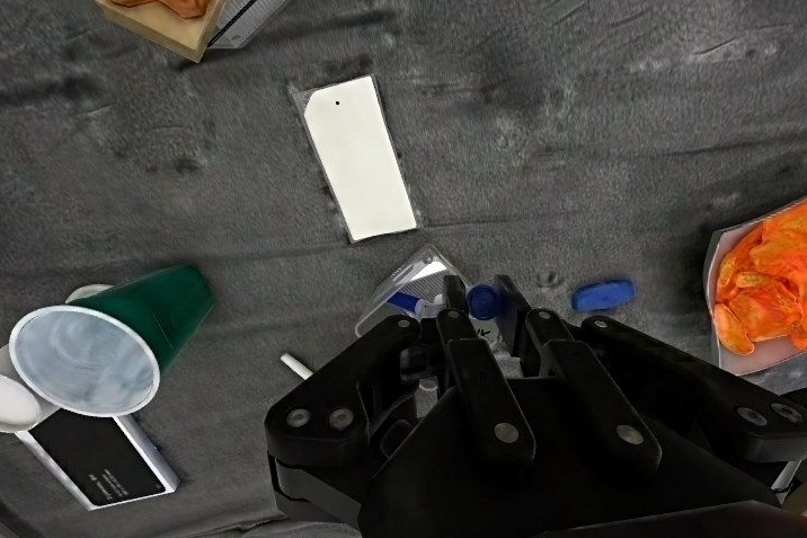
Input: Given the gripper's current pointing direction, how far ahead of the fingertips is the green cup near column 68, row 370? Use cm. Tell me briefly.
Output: About 8.6 centimeters along the axis.
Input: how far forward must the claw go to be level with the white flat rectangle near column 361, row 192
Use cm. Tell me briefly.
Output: 17.5 centimeters in the pointing direction.
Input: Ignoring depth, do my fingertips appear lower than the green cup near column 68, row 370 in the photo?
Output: No.
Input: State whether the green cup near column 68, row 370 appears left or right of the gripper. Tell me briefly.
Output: Hmm, left.
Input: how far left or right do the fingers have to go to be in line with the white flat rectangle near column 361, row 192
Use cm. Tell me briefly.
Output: Just about 7.8 centimeters to the left.
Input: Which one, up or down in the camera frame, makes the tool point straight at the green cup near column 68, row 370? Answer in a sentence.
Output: The answer is down.
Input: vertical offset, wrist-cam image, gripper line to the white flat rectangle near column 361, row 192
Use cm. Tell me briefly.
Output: Roughly 2.2 centimeters up.
